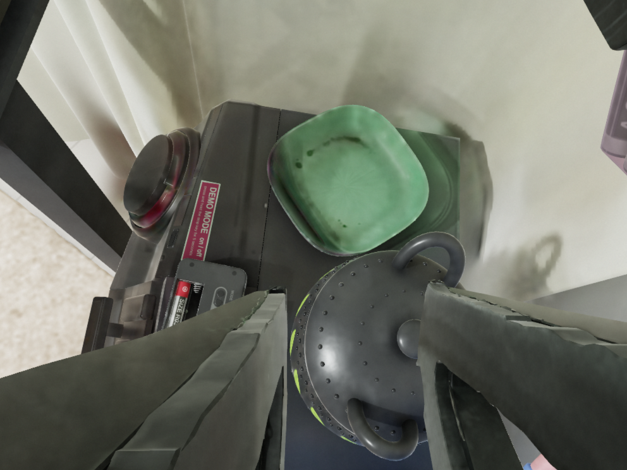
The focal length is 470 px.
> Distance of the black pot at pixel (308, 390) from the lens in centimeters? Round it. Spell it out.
twenty-nine centimetres
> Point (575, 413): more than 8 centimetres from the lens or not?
nope
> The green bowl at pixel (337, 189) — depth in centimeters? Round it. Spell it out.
forty-five centimetres
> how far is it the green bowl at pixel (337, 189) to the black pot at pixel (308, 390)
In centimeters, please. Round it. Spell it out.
twenty-one centimetres
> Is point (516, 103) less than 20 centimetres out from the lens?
nope
